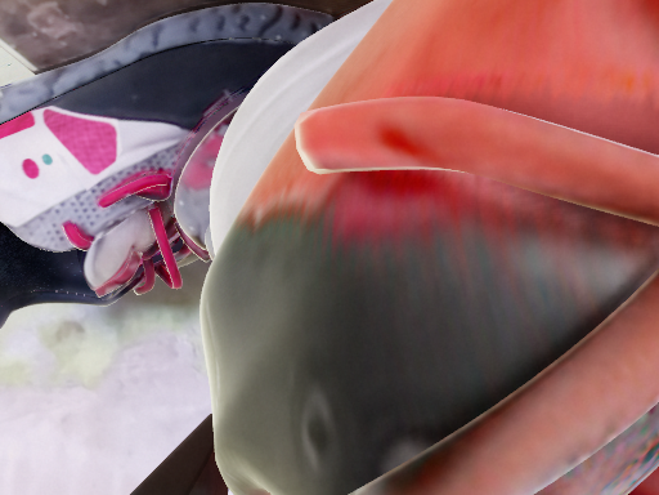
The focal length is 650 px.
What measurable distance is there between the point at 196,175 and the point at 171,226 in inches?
3.14

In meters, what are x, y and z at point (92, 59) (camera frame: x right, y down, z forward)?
(-0.124, -0.098, 0.340)

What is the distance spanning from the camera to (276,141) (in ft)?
0.31

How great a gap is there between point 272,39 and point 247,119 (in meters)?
0.21

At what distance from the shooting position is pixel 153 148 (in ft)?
1.03

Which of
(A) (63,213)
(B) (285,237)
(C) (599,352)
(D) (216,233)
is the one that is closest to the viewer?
(C) (599,352)

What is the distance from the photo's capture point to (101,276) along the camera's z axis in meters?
0.34

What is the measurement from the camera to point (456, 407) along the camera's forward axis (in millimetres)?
32

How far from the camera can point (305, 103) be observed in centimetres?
9.6

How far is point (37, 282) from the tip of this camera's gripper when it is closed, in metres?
0.34

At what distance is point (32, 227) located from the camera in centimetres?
29.6

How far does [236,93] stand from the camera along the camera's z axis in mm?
309

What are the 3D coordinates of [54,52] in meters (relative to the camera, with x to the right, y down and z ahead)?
(-0.146, -0.104, 0.348)

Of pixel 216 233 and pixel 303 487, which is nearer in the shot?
pixel 303 487

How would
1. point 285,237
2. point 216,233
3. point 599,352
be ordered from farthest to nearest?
1. point 216,233
2. point 285,237
3. point 599,352

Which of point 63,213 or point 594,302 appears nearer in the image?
point 594,302

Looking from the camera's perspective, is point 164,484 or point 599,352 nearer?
point 599,352

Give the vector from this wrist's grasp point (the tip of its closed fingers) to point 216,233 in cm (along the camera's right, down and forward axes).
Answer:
(-2.0, -3.5, 1.1)

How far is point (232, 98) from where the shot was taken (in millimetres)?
310

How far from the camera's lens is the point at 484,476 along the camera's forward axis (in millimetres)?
28

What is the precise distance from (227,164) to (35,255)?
34.0 cm

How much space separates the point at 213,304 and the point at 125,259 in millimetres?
305

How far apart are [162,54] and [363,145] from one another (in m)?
0.31

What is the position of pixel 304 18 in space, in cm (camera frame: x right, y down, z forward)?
(-1.2, -11.2, 31.9)

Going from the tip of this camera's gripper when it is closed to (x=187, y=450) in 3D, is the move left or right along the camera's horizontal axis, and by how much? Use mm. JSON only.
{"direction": "left", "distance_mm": 19}

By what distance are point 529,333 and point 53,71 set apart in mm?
369

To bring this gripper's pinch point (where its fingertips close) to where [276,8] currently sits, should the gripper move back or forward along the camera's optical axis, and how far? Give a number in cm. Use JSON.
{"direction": "forward", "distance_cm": 21.0}
